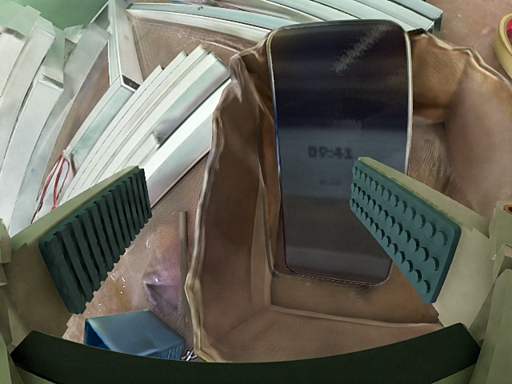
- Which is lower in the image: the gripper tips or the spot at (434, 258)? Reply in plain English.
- The spot at (434, 258) is lower in the image.
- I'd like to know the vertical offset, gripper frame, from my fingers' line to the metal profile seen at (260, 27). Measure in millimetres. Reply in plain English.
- 110 millimetres up in the tool frame.
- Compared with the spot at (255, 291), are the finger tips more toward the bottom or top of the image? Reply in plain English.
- The finger tips are nearer the top of the image than the spot at (255, 291).
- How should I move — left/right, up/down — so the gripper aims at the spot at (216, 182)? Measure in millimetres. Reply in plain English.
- Move the gripper 18 millimetres left and 13 millimetres down.
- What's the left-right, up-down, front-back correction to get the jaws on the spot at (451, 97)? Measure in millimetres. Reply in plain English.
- That's 135 millimetres right, 45 millimetres up and 45 millimetres forward.
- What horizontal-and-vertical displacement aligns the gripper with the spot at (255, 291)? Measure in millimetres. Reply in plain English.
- The offset is 4 millimetres right and 107 millimetres down.
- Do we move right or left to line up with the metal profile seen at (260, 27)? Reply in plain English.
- That's right.
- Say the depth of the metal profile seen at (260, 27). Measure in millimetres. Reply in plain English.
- It's 232 millimetres away.
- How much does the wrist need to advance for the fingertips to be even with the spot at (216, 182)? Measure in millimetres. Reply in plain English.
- It's 37 millimetres.
